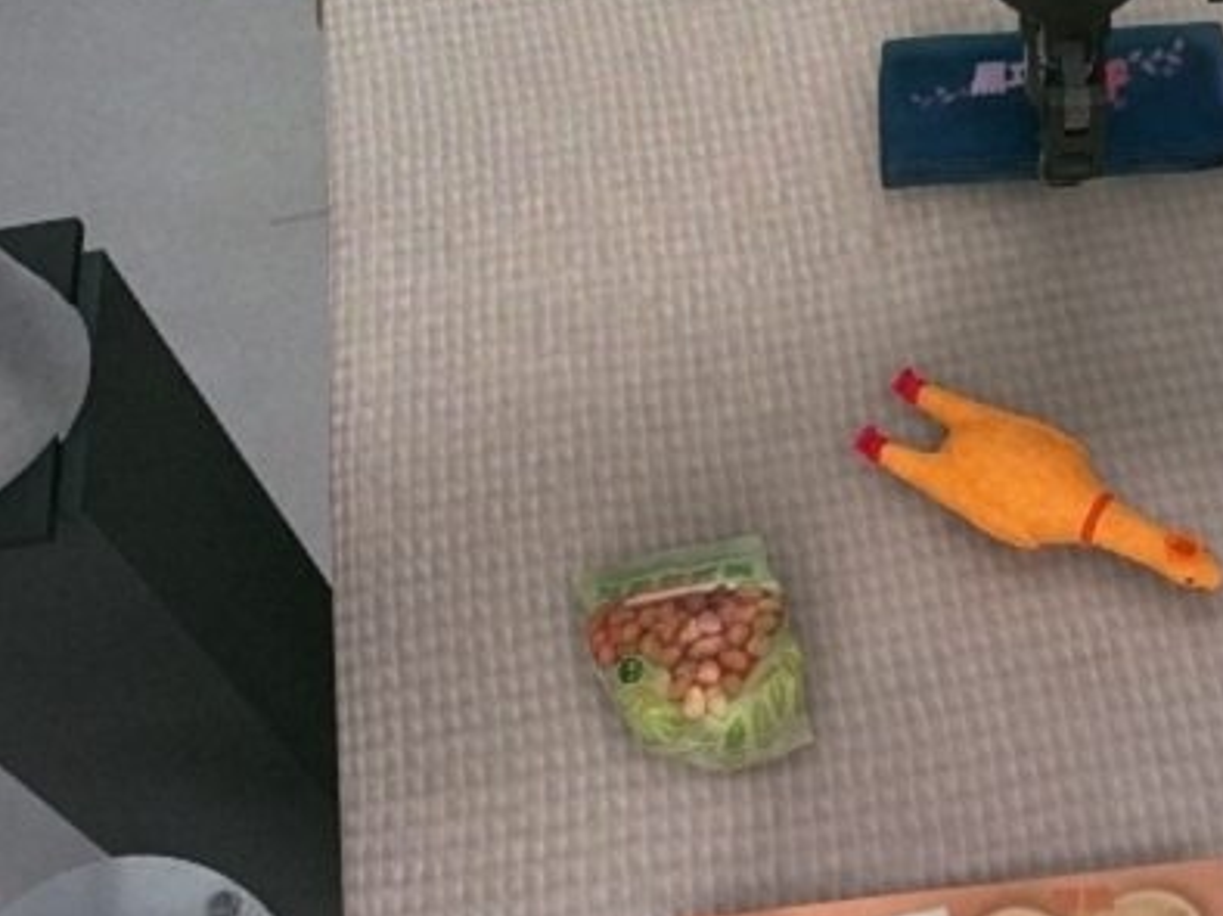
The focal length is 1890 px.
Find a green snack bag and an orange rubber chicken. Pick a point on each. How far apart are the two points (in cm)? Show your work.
Green snack bag: pixel (653, 638), depth ~ 74.2 cm
Orange rubber chicken: pixel (1004, 492), depth ~ 75.5 cm
Difference in the image plane ~ 14.9 cm
Depth difference = 75.5 - 74.2 = 1.3 cm
Straight-line distance = sqrt(difference in the image plane**2 + depth difference**2) = sqrt(14.9**2 + 1.3**2) = 15.0 cm
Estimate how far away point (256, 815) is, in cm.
111.9
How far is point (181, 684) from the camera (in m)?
0.967
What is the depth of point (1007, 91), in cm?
89.6
